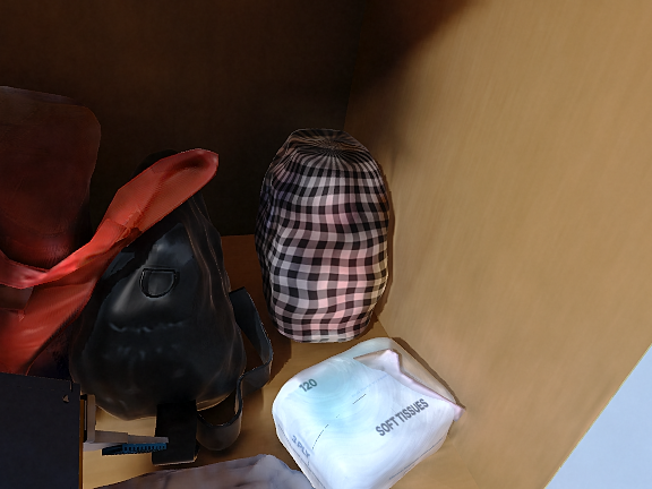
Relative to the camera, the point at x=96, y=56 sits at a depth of 51.7 cm.
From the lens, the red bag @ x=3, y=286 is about 33.0 cm away.
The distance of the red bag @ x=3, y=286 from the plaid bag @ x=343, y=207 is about 30.2 cm.
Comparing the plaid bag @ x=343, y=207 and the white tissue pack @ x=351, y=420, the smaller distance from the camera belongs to the white tissue pack.
